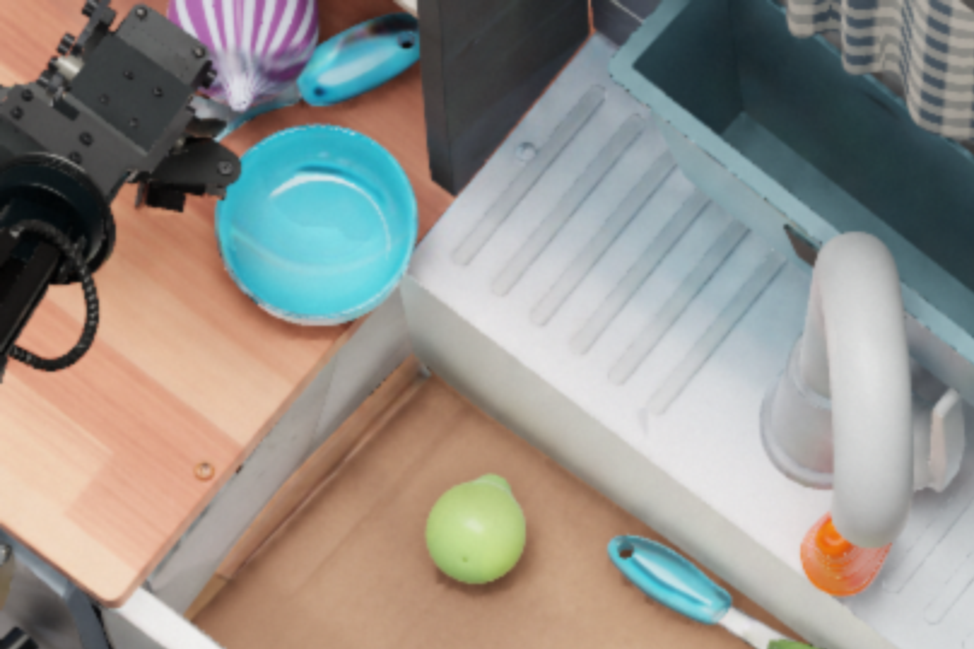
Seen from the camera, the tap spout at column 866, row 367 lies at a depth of eight feet.
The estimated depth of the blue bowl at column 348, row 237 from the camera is eight feet.
